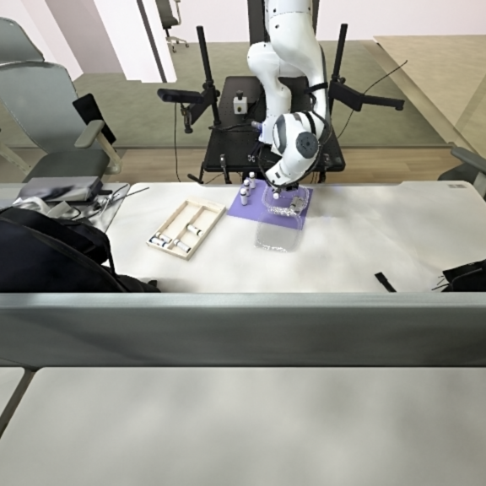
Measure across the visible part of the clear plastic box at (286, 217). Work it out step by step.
Actual size ≈ 16.3 cm
Opposite edges: (261, 212), (302, 221)
Apparent size = sqrt((302 - 261)^2 + (221 - 212)^2) = 42 px
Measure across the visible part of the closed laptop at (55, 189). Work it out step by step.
Actual size ≈ 31.1 cm
Opposite edges: (20, 190), (93, 188)
Apparent size = sqrt((93 - 20)^2 + (190 - 188)^2) = 73 px
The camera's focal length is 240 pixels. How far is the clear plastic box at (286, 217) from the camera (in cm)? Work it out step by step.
Distance from the camera = focal length * actual size / apparent size = 240 * 16.3 / 42 = 93.1 cm
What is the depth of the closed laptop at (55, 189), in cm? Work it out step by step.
Distance from the camera = focal length * actual size / apparent size = 240 * 31.1 / 73 = 102.2 cm
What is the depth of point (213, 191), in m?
1.108
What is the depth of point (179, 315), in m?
0.373
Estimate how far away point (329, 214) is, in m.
1.013
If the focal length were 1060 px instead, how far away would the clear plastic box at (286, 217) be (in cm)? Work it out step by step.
Distance from the camera = focal length * actual size / apparent size = 1060 * 16.3 / 42 = 411.4 cm
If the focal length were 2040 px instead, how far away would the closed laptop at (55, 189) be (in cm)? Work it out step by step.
Distance from the camera = focal length * actual size / apparent size = 2040 * 31.1 / 73 = 869.1 cm
